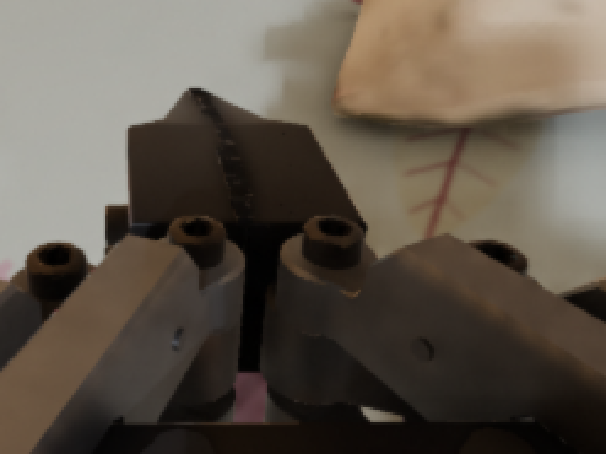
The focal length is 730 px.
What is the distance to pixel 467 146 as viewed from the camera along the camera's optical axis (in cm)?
35.4

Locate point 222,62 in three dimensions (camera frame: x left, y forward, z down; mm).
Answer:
(45, 403, -92)

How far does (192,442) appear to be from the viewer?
0.157ft

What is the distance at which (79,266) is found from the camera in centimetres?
5.9

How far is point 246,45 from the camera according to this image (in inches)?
15.93

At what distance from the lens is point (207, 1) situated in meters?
0.42

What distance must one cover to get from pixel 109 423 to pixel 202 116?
0.06 meters

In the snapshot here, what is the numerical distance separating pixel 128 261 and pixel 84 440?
0.01 meters

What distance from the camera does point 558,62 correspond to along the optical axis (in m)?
0.29

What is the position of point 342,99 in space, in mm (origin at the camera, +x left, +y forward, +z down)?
(-17, 354, -61)

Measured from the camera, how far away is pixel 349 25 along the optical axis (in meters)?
0.40

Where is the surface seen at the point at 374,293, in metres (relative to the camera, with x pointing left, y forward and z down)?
(-0.005, 0.063, 0.005)

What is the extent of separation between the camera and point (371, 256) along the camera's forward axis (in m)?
0.07

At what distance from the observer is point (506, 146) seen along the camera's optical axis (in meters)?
0.35
